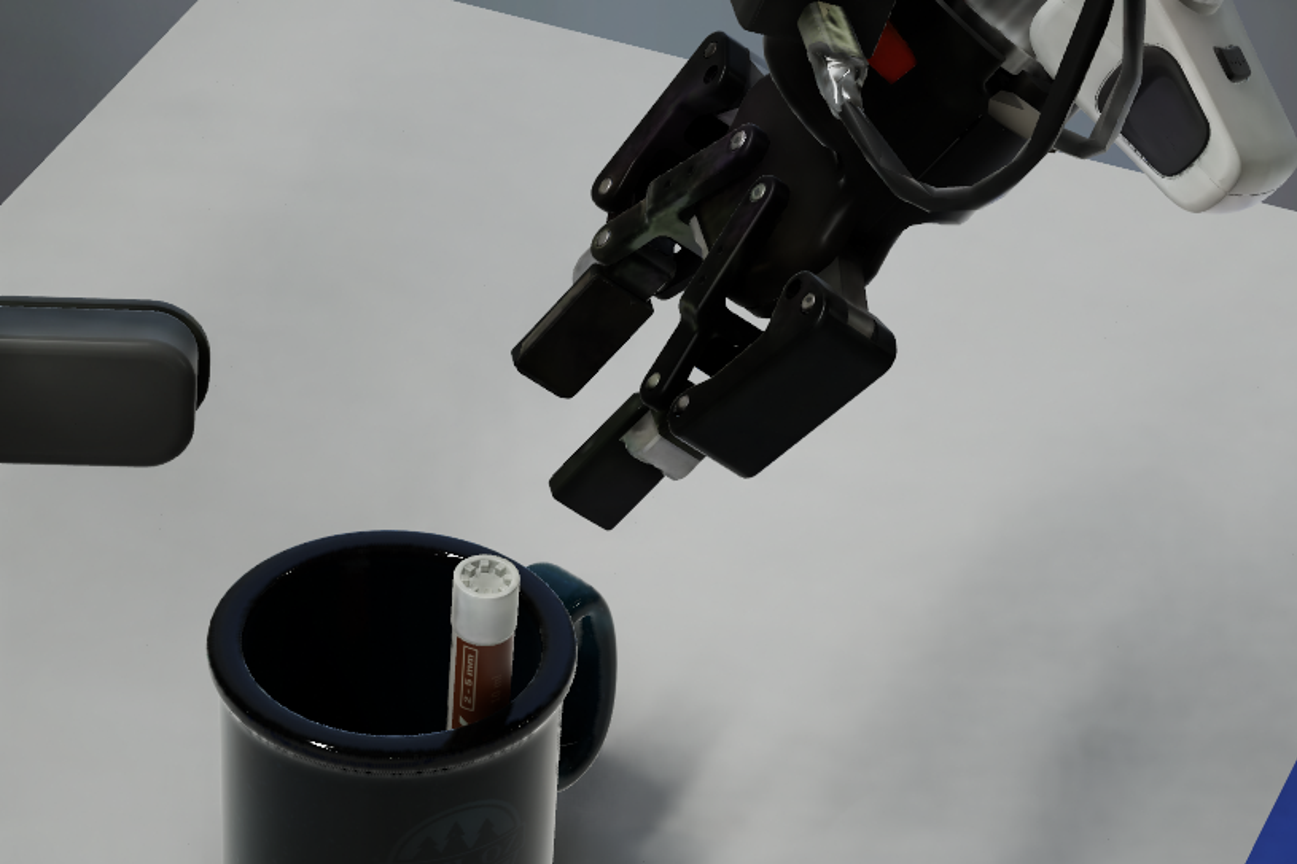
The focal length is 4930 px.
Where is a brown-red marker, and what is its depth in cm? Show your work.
Position in the image: (479, 686)
Edge pixels: (452, 641), (513, 645)
Size in pixels = √((513 - 452)² + (645 - 641)²) = 61 px
Physical size ≈ 1.7 cm
Distance from the camera = focal length × physical size / size in pixels = 4930 × 1.7 / 61 = 137.4 cm
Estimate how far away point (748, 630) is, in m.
1.551
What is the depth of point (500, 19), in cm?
184.0
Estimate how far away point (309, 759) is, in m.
1.352
